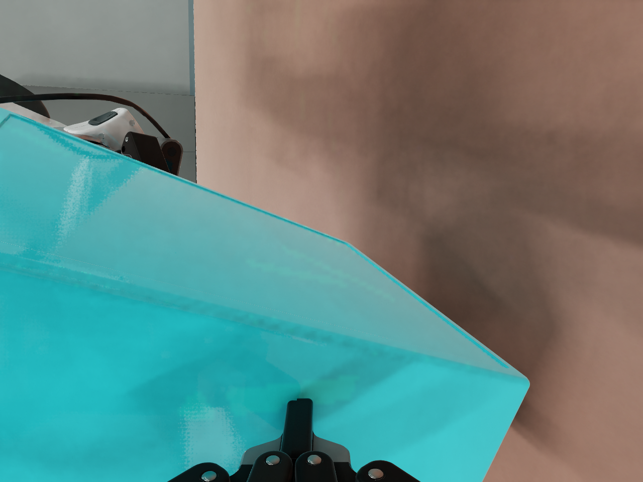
> Depth estimate for the spot at 611,215, please.
roughly 0.270 m
> How much distance separates the camera from the spot at 1,350?
roughly 0.128 m
> The spot at 575,103 is how far from the camera?
roughly 0.285 m
> Would you say the spot at 392,80 sits under 0.9 m away from the camera?
yep
> Please verify whether the lens is less than 0.092 m from the spot at 227,365.
nope
> What is the depth value of the spot at 85,313?
roughly 0.136 m
> Is the spot at 535,168 at less than 0.2 m from the camera?
nope
